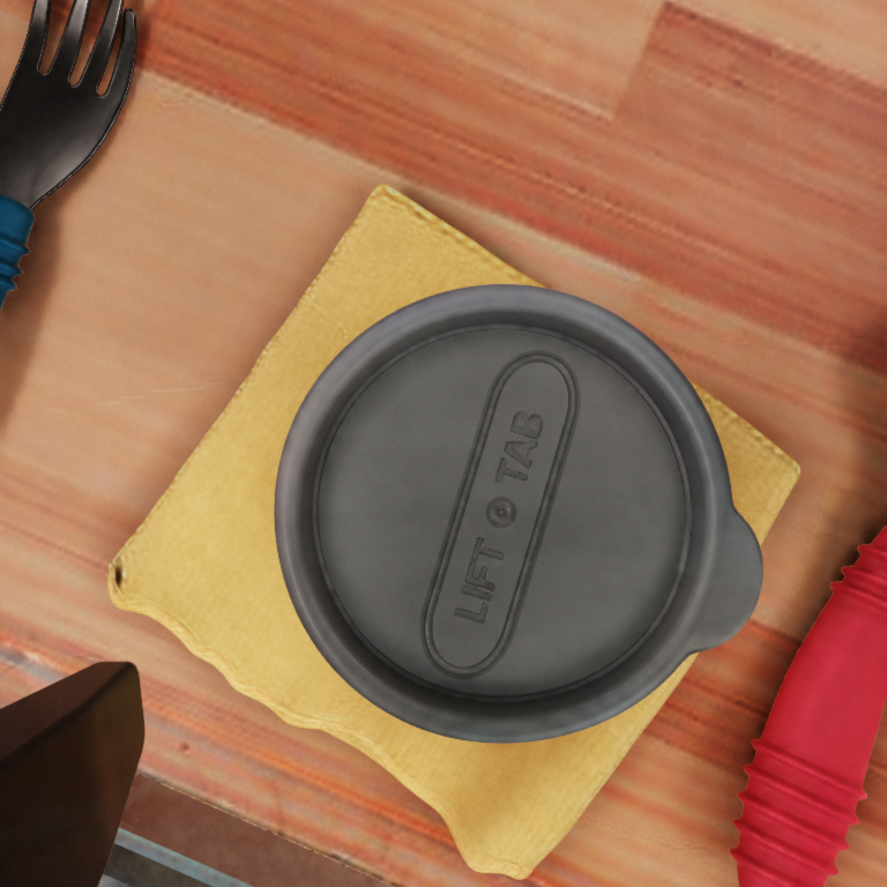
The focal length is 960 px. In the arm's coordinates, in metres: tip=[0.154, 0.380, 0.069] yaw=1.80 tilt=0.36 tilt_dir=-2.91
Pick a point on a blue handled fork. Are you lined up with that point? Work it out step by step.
Blue handled fork: pixel (49, 136)
Spot straight below the gripper: (508, 659)
Error right in the image ≈ -0.096 m
Error up in the image ≈ 0.108 m
Image right, in the arm's axes = (cos(yaw), sin(yaw)) = (cos(1.80), sin(1.80)) = (-0.227, 0.974)
Image up, in the arm's axes = (-sin(yaw), cos(yaw)) = (-0.974, -0.227)
Move = error right × image right + error up × image up = -0.096 × (-0.227, 0.974) + 0.108 × (-0.974, -0.227) = (-0.083, -0.118) m
Target = tip + move = (0.154, 0.380) + (-0.083, -0.118) = (0.071, 0.262) m
Length of the move = √((-0.083)² + (-0.118)²) = 0.144 m
Lined up (within 0.02 m)? 0.144 ≥ 0.02, so no
